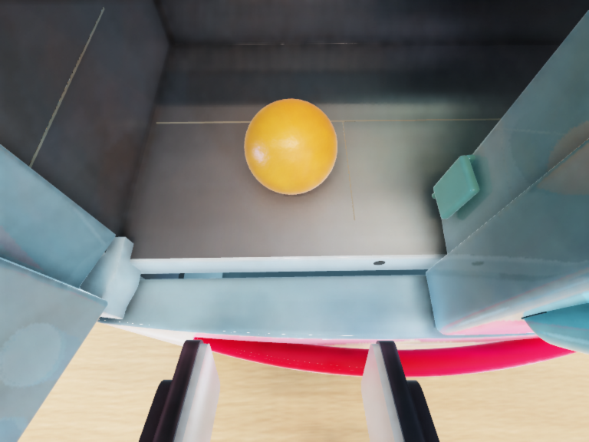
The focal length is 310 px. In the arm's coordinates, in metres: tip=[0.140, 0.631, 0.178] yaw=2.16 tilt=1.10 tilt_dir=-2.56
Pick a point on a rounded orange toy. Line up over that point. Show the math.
Rounded orange toy: pixel (296, 131)
Spot straight below the gripper: (291, 366)
Error right in the image ≈ 0.002 m
Error up in the image ≈ 0.093 m
Image right, in the arm's axes = (cos(yaw), sin(yaw)) = (cos(2.16), sin(2.16)) = (-0.556, 0.831)
Image up, in the arm's axes = (-sin(yaw), cos(yaw)) = (-0.831, -0.556)
Move = error right × image right + error up × image up = 0.002 × (-0.556, 0.831) + 0.093 × (-0.831, -0.556) = (-0.078, -0.050) m
Goal = tip + move = (0.140, 0.631) + (-0.078, -0.050) = (0.062, 0.581) m
Distance to move = √((-0.078)² + (-0.050)²) = 0.093 m
Already lined up (within 0.02 m)? 0.093 ≥ 0.02, so no
